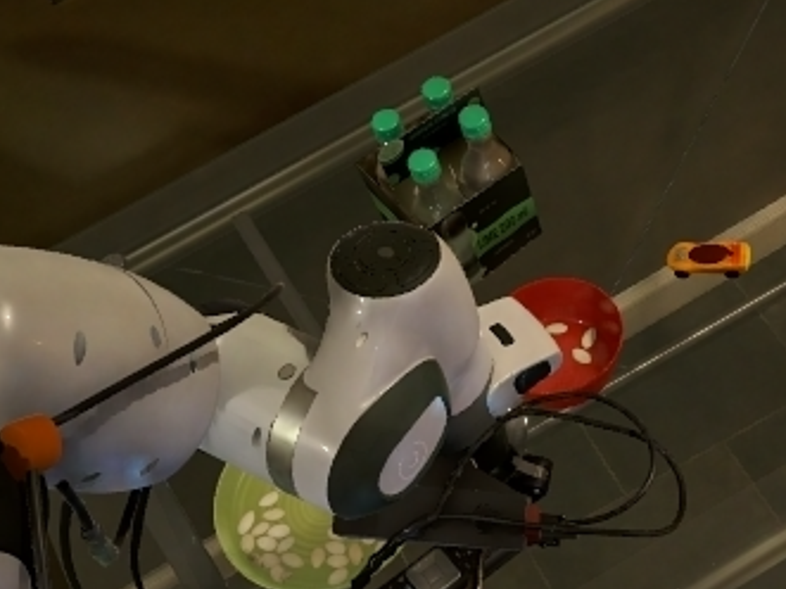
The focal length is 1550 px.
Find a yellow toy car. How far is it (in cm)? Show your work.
Location: (708, 260)
Endpoints: (667, 260), (750, 260)
Apparent size = 750 - 667 = 83 px
Actual size ≈ 7.3 cm
Depth = focal length * actual size / apparent size = 1550 * 7.3 / 83 = 136.3 cm
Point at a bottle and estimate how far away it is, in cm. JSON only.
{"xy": [442, 195], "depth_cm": 133.0}
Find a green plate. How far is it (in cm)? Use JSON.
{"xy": [233, 485], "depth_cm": 134.6}
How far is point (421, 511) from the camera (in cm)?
103.5
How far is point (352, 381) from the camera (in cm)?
92.2
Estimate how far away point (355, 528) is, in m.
1.043
